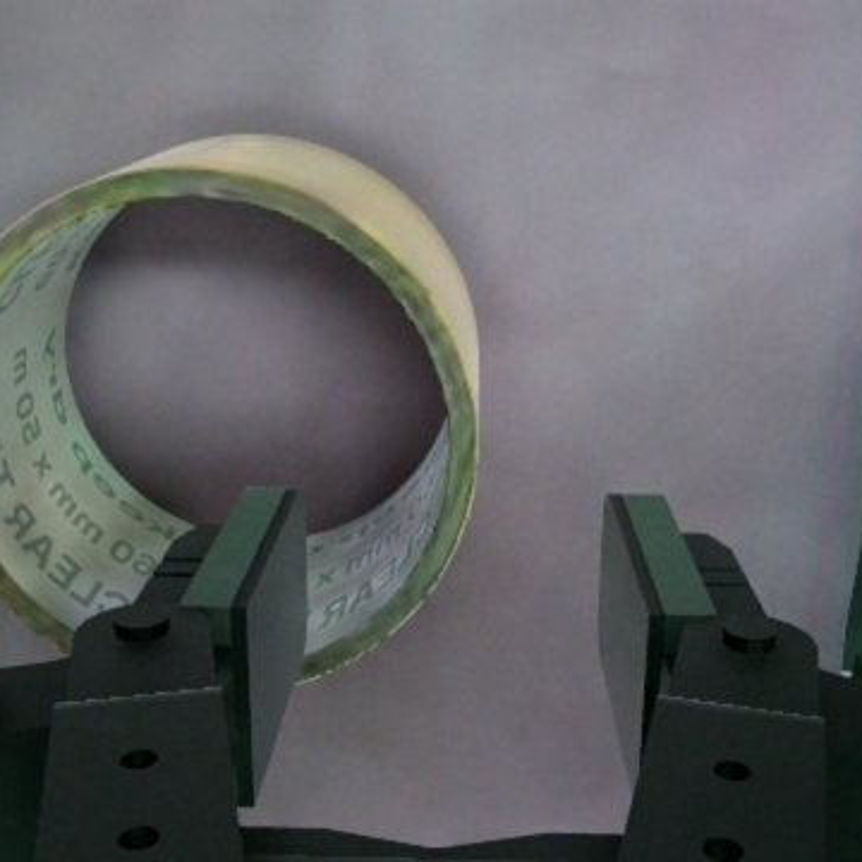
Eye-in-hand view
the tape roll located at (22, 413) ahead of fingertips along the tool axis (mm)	80
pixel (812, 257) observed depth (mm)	251
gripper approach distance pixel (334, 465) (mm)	107
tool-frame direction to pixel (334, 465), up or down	down
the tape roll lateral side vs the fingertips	left
